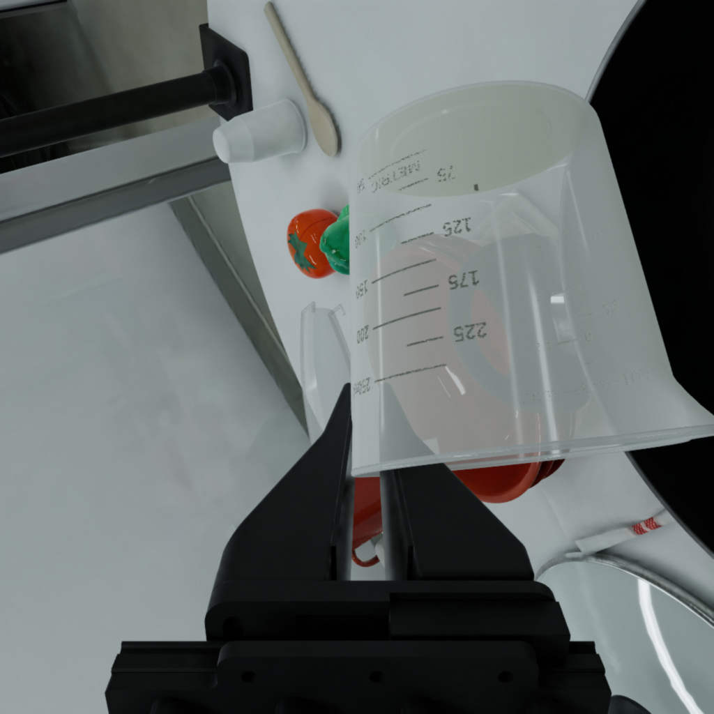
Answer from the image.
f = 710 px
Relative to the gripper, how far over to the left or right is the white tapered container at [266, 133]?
left: 7.6 centimeters
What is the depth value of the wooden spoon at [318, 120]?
56.9 centimeters
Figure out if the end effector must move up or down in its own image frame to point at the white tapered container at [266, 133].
up
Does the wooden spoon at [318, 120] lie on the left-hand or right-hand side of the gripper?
left
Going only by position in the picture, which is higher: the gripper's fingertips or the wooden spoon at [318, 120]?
the wooden spoon at [318, 120]
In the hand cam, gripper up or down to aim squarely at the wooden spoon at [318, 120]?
up
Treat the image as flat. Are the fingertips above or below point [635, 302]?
below
